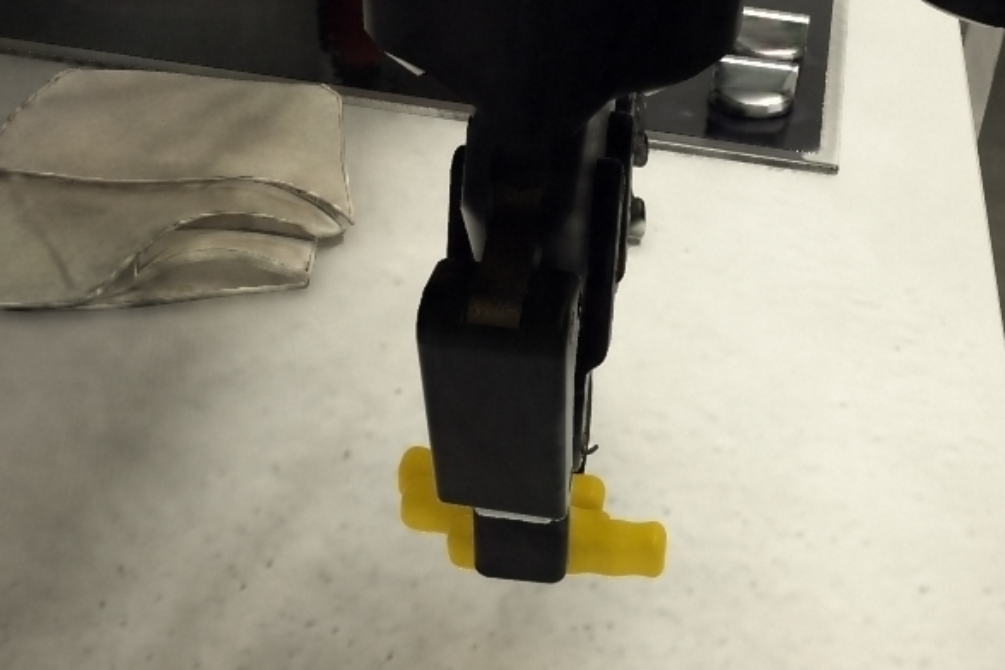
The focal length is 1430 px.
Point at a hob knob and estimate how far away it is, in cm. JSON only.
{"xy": [734, 77], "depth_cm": 71.2}
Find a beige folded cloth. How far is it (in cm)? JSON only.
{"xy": [187, 156], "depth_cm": 59.4}
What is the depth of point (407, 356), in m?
0.521
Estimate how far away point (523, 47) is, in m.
0.250
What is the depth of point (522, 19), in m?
0.247
